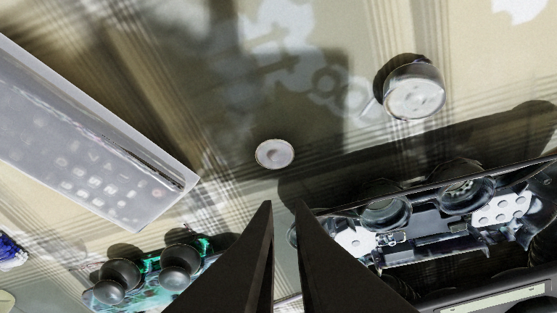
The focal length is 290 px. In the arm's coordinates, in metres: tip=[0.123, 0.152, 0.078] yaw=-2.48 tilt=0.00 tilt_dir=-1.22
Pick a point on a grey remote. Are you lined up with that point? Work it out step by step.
Grey remote: at (43, 106)
Where the gripper would land: (281, 155)
Gap right in the picture ≈ -0.105 m
Gap up in the picture ≈ 0.040 m
Picture right, in the arm's axes = (cos(yaw), sin(yaw)) = (cos(-2.48), sin(-2.48)) = (-0.789, -0.614)
Picture up, in the arm's axes = (-sin(yaw), cos(yaw)) = (0.614, -0.789)
Move = gap right × picture right + gap up × picture up = -0.105 × (-0.789, -0.614) + 0.040 × (0.614, -0.789) = (0.107, 0.033) m
Target = tip + move = (0.123, 0.152) + (0.107, 0.033) = (0.230, 0.185) m
Distance to move = √(0.107² + 0.033²) = 0.112 m
Lined up (within 0.02 m)? 0.112 ≥ 0.02, so no
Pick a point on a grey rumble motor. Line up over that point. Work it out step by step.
Grey rumble motor: at (425, 96)
Where the gripper would land: (281, 155)
Gap right in the picture ≈ 0.066 m
Gap up in the picture ≈ 0.034 m
Picture right, in the arm's axes = (cos(yaw), sin(yaw)) = (cos(-2.48), sin(-2.48)) = (-0.789, -0.614)
Picture up, in the arm's axes = (-sin(yaw), cos(yaw)) = (0.614, -0.789)
Move = gap right × picture right + gap up × picture up = 0.066 × (-0.789, -0.614) + 0.034 × (0.614, -0.789) = (-0.031, -0.067) m
Target = tip + move = (0.123, 0.152) + (-0.031, -0.067) = (0.092, 0.085) m
Distance to move = √((-0.031)² + (-0.067)²) = 0.074 m
Lined up already (within 0.02 m)? 0.074 ≥ 0.02, so no
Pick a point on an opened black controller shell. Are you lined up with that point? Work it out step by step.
Opened black controller shell: at (521, 204)
Where the gripper would land: (281, 155)
Gap right in the picture ≈ 0.143 m
Gap up in the picture ≈ -0.043 m
Picture right, in the arm's axes = (cos(yaw), sin(yaw)) = (cos(-2.48), sin(-2.48)) = (-0.789, -0.614)
Picture up, in the arm's axes = (-sin(yaw), cos(yaw)) = (0.614, -0.789)
Move = gap right × picture right + gap up × picture up = 0.143 × (-0.789, -0.614) + (-0.043) × (0.614, -0.789) = (-0.139, -0.054) m
Target = tip + move = (0.123, 0.152) + (-0.139, -0.054) = (-0.016, 0.098) m
Distance to move = √((-0.139)² + (-0.054)²) = 0.149 m
Lined up (within 0.02 m)? 0.149 ≥ 0.02, so no
